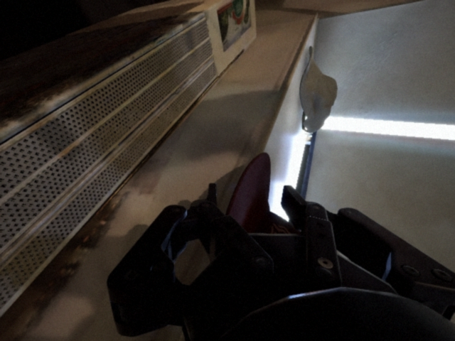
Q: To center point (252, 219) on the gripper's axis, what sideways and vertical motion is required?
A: 0.6 cm right, 3.5 cm down.
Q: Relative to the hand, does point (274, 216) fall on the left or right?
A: Right.
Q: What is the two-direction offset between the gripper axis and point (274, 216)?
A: 4.1 cm right, 5.5 cm down.
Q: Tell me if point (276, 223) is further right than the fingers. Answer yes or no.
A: Yes.
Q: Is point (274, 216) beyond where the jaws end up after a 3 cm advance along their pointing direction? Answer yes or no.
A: Yes.
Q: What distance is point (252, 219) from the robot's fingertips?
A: About 3.6 cm.
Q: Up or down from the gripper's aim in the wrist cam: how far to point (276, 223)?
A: 5.6 cm down.
